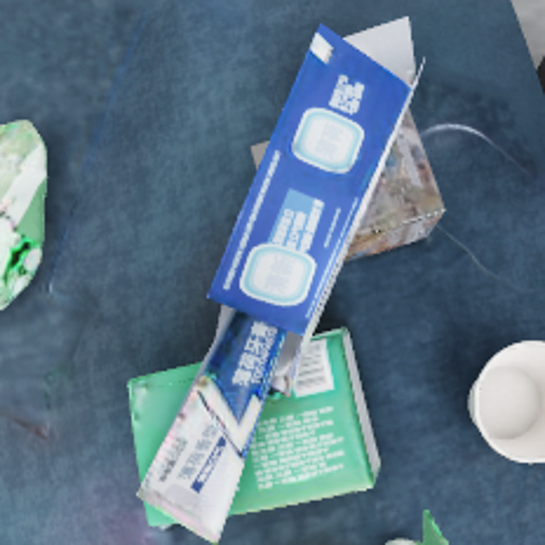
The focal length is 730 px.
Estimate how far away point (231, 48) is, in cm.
54.3
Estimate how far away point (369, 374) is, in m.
0.504
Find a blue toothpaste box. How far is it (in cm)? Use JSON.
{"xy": [299, 207], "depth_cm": 41.3}
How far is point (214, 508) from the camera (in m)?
0.416
